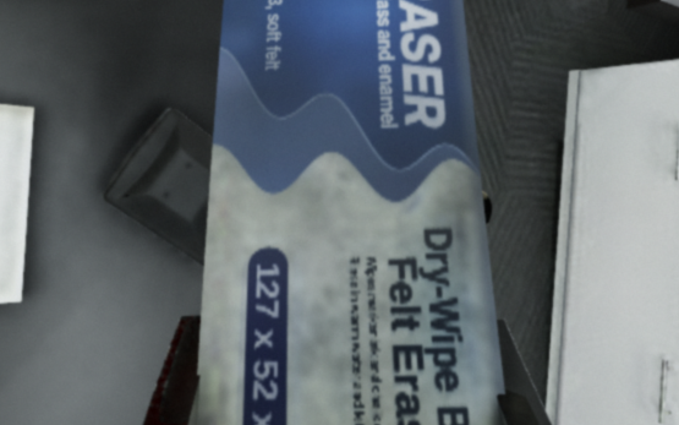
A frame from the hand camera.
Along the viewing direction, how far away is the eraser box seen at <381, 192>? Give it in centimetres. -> 11.6 cm
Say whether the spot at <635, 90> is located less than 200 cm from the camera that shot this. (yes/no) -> Yes
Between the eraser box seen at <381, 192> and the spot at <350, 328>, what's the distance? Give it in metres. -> 0.025 m
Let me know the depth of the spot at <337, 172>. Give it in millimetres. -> 117 mm
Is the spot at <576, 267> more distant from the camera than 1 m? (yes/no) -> Yes
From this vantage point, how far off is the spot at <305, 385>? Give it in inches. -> 4.2 in
